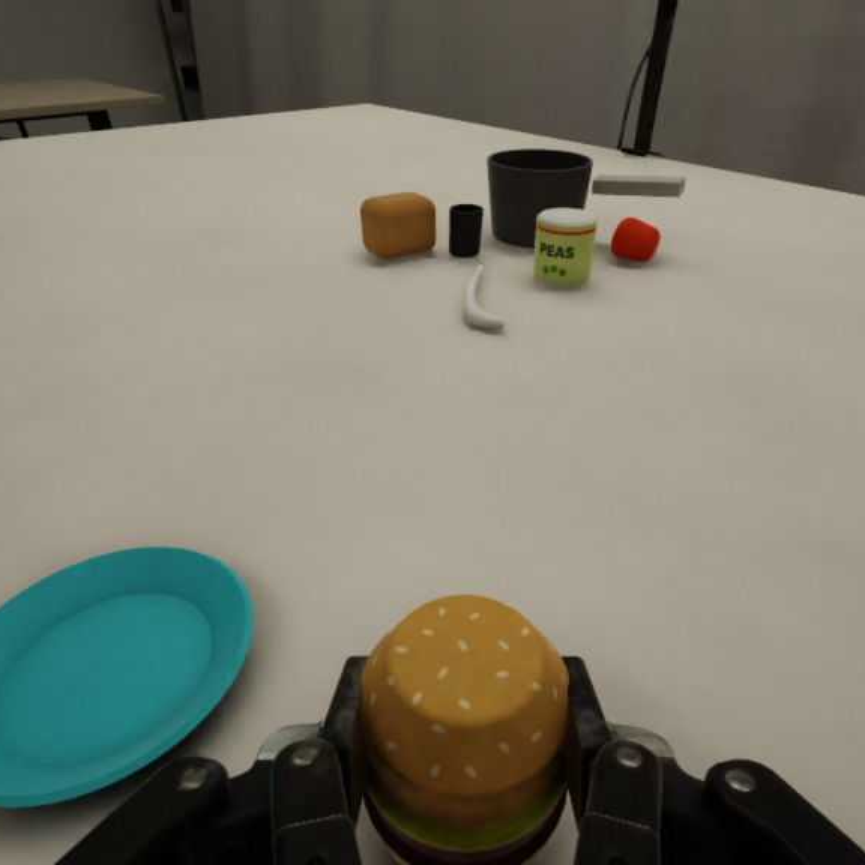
TCP delta to the green can: Right 8.0 cm; up 14.1 cm; forward 34.8 cm.
gripper tip distance to the black cup: 44.6 cm.
Up/down (gripper camera) from the tool axis to the blue dish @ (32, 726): Down.
claw alignment to the toy loaf: Left 5.2 cm; up 18.2 cm.
measured depth of the blue dish: 19.6 cm.
